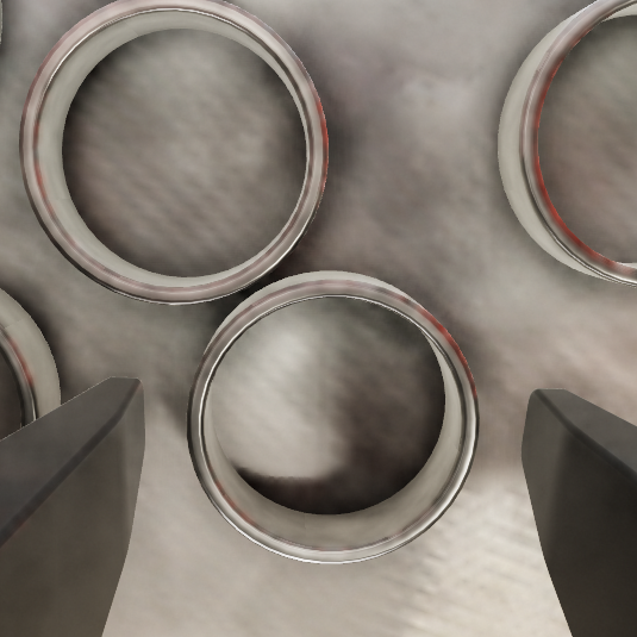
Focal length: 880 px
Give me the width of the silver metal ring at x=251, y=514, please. 3.8 centimeters.
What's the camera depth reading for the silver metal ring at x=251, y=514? 11.6 centimeters.
